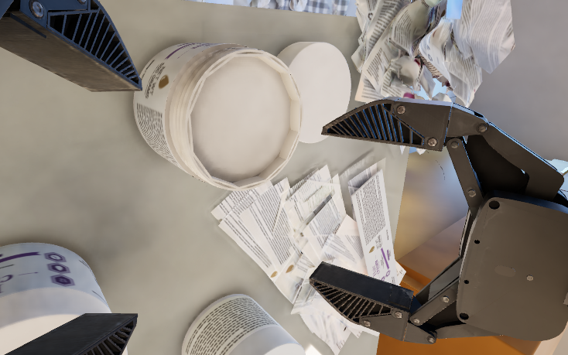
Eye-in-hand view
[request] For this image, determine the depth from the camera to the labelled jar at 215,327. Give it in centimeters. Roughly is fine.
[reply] 34
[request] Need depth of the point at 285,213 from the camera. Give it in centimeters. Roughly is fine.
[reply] 40
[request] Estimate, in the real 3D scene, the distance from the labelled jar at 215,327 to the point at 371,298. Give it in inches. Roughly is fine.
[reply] 7
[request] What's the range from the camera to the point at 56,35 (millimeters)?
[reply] 108
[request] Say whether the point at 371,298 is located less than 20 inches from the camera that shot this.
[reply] yes
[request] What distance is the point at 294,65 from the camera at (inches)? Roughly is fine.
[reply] 12
